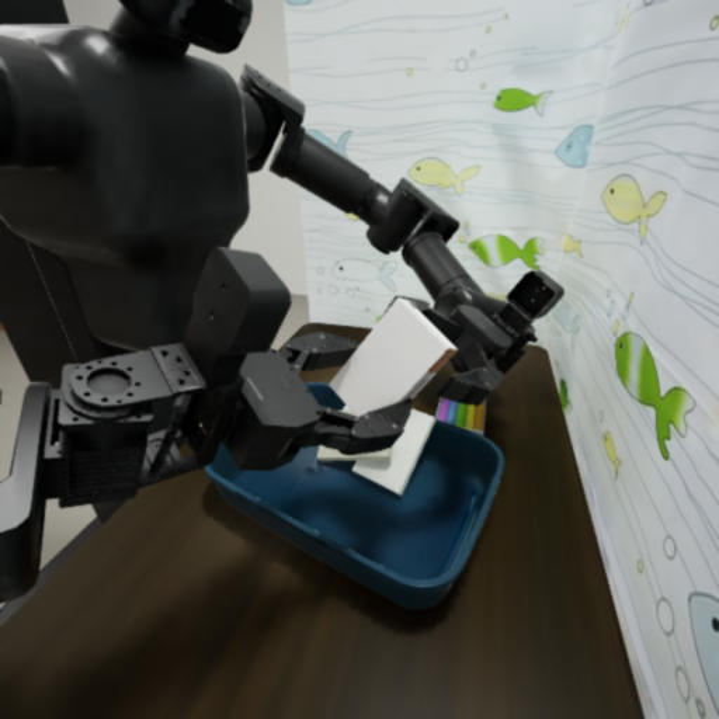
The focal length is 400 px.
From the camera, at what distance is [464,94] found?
2.449 feet

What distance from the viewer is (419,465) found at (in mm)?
584

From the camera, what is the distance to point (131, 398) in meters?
0.211

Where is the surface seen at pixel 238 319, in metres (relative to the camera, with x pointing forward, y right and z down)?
(0.209, -0.064, -0.021)

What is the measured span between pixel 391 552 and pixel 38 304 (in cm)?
61.3

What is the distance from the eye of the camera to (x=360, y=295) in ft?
3.281

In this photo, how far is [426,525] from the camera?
49.2 cm

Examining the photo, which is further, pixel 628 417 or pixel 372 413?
pixel 628 417

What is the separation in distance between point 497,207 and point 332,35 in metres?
0.463

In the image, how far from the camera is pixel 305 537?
0.430 meters

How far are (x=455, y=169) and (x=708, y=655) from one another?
0.802 metres

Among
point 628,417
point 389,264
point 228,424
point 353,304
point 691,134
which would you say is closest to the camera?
point 228,424

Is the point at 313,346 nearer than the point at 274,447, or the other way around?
the point at 274,447

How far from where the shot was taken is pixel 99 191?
399 millimetres

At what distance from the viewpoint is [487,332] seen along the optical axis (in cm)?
48.6

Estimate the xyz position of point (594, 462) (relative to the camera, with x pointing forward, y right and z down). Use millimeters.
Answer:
(529, 315, 138)

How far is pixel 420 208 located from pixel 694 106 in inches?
16.79
